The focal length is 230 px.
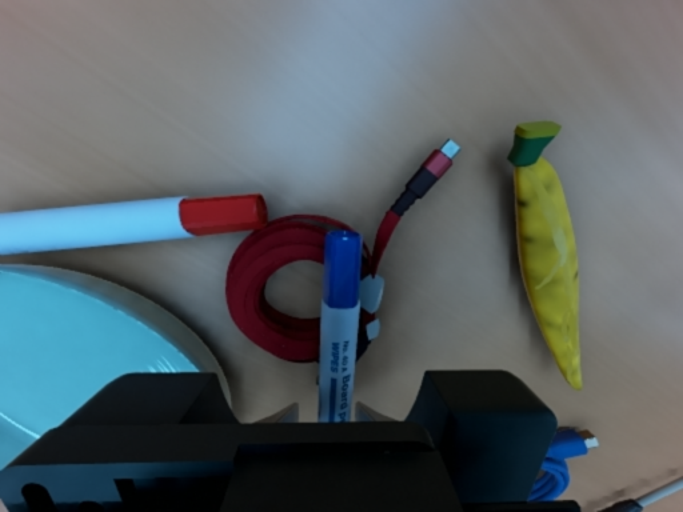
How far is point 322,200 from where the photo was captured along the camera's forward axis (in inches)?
4.30

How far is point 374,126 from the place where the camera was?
3.86 inches

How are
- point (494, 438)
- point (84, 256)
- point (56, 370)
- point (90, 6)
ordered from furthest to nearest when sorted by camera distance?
point (56, 370) > point (84, 256) > point (90, 6) > point (494, 438)

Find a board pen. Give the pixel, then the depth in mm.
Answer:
(340, 356), 104 mm

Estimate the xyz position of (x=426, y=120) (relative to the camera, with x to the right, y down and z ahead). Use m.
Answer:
(0.036, -0.058, 0.097)

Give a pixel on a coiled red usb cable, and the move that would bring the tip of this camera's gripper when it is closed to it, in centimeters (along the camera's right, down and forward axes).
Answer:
(252, 266), offset (-3.4, -8.9, -3.0)

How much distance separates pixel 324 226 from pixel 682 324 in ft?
0.753

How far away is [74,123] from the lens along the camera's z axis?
0.314 ft

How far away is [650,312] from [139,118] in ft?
0.953

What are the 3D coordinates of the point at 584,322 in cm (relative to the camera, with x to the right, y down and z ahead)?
(14.9, 4.1, 13.9)

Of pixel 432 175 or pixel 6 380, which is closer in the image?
pixel 432 175

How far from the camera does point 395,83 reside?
0.303ft

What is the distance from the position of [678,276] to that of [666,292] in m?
0.010

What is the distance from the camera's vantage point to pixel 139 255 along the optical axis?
0.387ft

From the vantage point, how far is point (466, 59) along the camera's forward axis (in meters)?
0.090

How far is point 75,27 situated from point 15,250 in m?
0.094

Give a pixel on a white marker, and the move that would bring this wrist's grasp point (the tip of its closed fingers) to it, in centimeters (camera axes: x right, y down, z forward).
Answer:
(120,219), offset (-8.2, -10.9, -4.6)

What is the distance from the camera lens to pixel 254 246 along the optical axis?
4.16 inches

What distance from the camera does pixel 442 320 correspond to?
0.449 ft

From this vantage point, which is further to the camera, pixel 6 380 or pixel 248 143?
pixel 6 380
